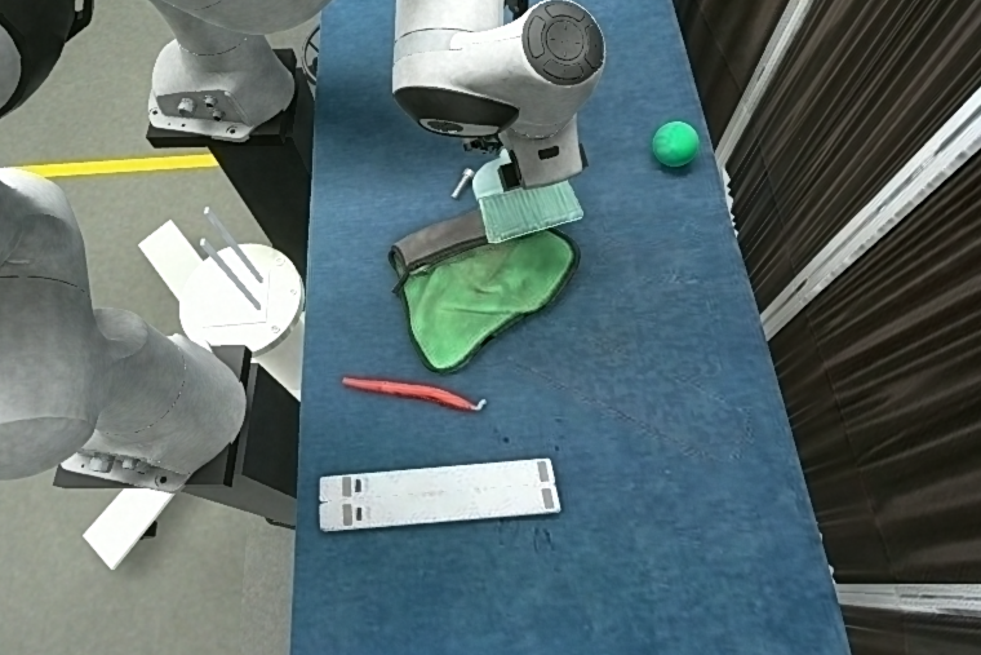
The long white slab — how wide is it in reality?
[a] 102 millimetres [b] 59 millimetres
b
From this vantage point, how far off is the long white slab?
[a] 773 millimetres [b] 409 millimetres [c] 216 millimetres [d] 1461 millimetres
a
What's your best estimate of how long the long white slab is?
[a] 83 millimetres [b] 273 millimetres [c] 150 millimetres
b
